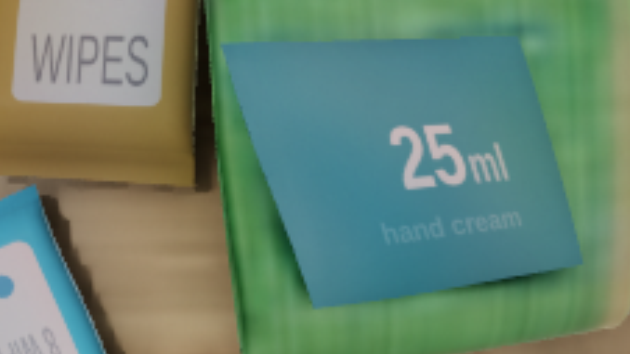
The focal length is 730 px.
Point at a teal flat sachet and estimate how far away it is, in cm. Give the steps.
Position in the image: (397, 118)
Endpoints: (381, 39), (426, 292)
Apparent size = sqrt((426 - 381)^2 + (292 - 39)^2) = 257 px
Physical size ≈ 9.1 cm
Distance = focal length * physical size / apparent size = 730 * 9.1 / 257 = 25.8 cm
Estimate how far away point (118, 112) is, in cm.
25.0
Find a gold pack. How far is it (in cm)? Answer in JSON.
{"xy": [96, 45], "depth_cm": 25.2}
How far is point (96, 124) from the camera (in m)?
0.250
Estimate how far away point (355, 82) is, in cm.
25.1
